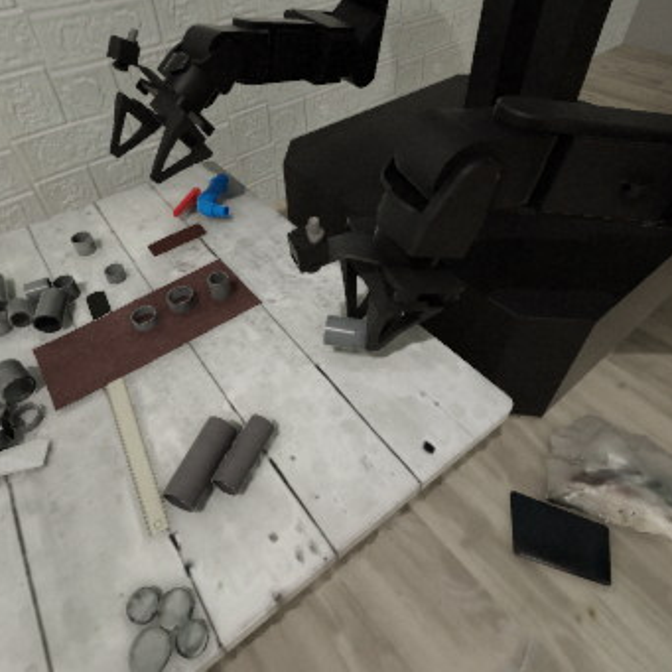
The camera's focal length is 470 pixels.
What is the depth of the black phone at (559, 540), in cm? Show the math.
True size: about 7.6 cm
Endpoints: (550, 567), (569, 512)
Apparent size = sqrt((569 - 550)^2 + (567 - 512)^2) = 58 px
Distance = focal length * true size / apparent size = 470 * 7.6 / 58 = 61.6 cm
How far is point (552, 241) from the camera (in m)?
0.64
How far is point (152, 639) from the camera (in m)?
0.31
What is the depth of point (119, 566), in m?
0.34
